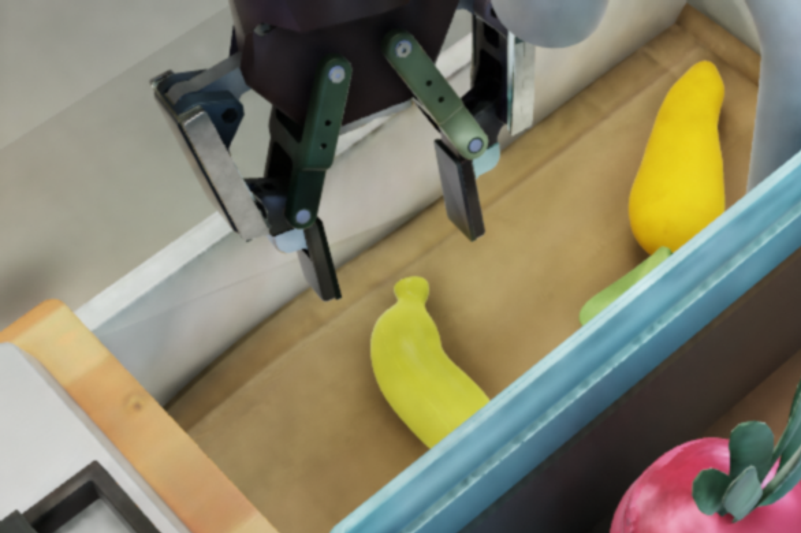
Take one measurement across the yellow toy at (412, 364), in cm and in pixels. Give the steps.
Actual size ≈ 3.0 cm
Opposite edges: (378, 383), (442, 349)
Size in pixels = √((442 − 378)² + (383 − 349)²) = 72 px
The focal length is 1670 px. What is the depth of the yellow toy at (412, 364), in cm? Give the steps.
Depth = focal length × actual size ÷ size in pixels = 1670 × 3.0 ÷ 72 = 69.6 cm
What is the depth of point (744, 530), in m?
0.38
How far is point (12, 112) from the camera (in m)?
1.45
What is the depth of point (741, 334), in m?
0.44
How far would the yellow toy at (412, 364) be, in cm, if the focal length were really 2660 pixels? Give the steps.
Depth = focal length × actual size ÷ size in pixels = 2660 × 3.0 ÷ 72 = 110.8 cm
